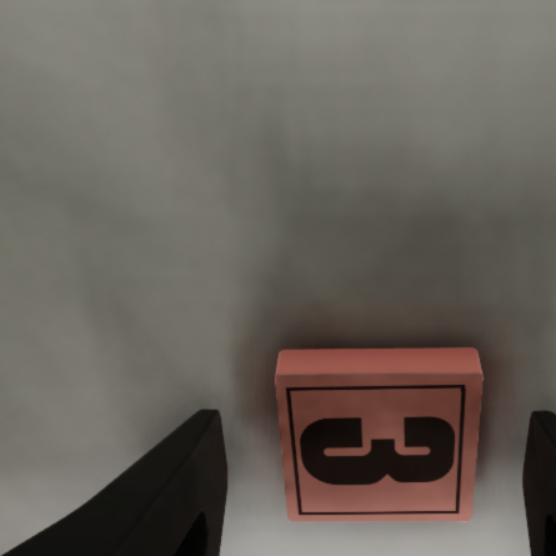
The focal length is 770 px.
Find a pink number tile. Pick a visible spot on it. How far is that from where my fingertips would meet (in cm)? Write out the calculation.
Where the fingertips would meet: at (374, 442), depth ≈ 11.5 cm
Pink number tile: at (392, 402), depth ≈ 11.3 cm
Ahead = object depth - fingertip depth = 11.3 - 11.5 = -0.2 cm
Right of the fingertips ≈ 0.3 cm
Down from the fingertips ≈ -0.6 cm
Distance = sqrt(ahead^2 + right^2 + down^2) = sqrt((-0.2)^2 + 0.3^2 + (-0.6)^2) = 0.7 cm
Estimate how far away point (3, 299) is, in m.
0.113
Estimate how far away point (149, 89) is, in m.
0.097
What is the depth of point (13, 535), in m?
0.139
